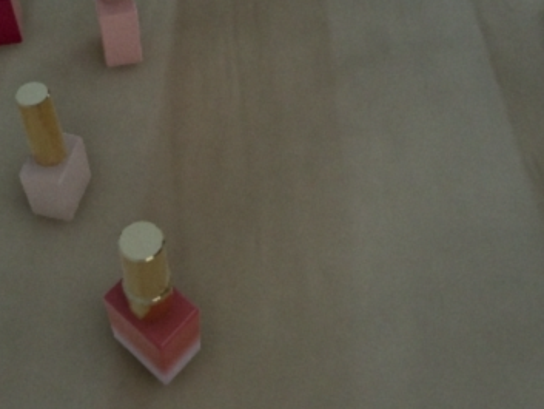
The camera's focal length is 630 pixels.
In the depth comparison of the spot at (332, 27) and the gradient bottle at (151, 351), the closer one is the gradient bottle at (151, 351).
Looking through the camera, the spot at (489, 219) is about 32.2 cm away.
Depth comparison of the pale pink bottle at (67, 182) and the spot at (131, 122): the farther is the spot at (131, 122).
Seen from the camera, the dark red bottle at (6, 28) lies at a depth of 35.3 cm.
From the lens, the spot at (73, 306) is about 27.7 cm away.
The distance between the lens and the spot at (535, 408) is 27.3 cm.
